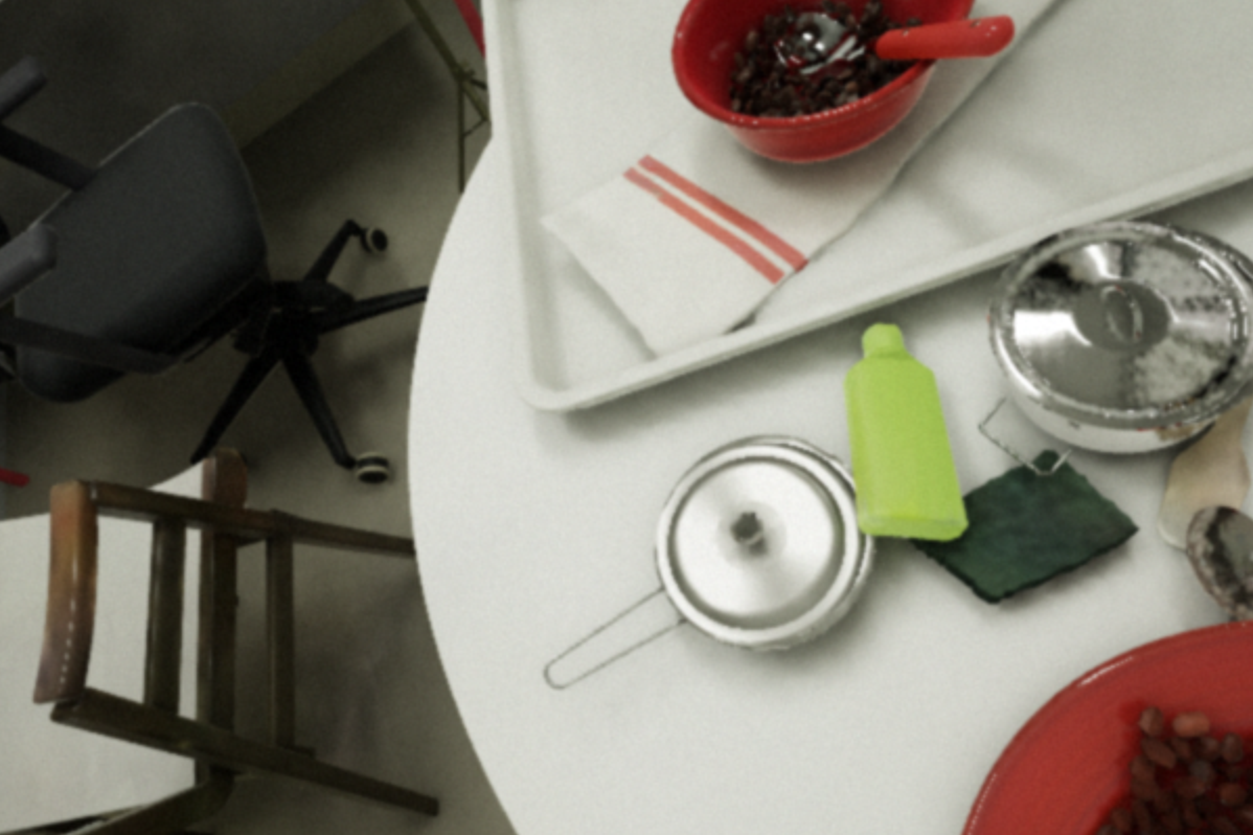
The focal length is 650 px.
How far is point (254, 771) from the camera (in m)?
0.811
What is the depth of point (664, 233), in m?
0.395
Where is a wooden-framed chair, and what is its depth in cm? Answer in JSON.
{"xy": [118, 645], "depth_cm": 92.8}
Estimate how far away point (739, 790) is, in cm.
28.7
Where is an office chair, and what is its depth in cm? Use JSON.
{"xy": [109, 241], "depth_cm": 113.7}
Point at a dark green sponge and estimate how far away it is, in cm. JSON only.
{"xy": [1076, 520], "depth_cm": 26.9}
